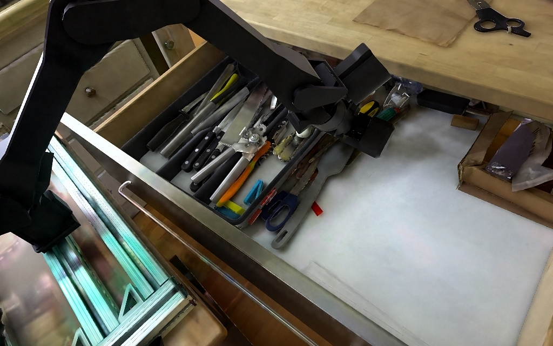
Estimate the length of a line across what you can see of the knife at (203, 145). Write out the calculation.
True span: about 19.0 cm
Endpoints: (183, 171), (237, 104)
Span in pixels = sqrt((237 - 183)^2 + (171 - 104)^2) = 86 px
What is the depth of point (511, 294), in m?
0.473
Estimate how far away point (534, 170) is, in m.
0.506
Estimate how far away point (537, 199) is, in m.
0.509
